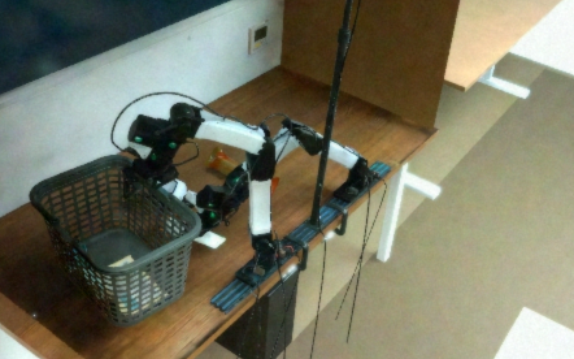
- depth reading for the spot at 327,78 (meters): 3.04
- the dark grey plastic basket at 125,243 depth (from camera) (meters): 2.15
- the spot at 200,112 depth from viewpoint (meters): 1.75
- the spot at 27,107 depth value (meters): 2.15
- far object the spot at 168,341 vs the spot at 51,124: spot at 51,124
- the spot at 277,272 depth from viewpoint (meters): 2.13
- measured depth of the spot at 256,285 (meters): 2.08
